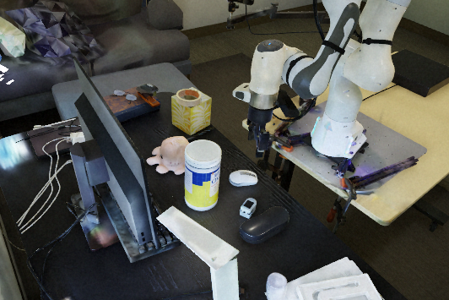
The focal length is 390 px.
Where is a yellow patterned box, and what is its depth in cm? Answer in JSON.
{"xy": [186, 122], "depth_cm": 149.9}
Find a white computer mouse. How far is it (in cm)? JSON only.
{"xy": [236, 177], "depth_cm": 131.3}
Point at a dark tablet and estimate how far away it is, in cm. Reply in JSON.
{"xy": [39, 143], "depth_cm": 142.7}
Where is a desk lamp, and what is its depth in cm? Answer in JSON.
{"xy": [218, 250], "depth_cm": 63.9}
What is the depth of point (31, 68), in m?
2.39
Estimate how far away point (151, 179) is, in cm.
132.8
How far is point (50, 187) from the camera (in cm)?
127.9
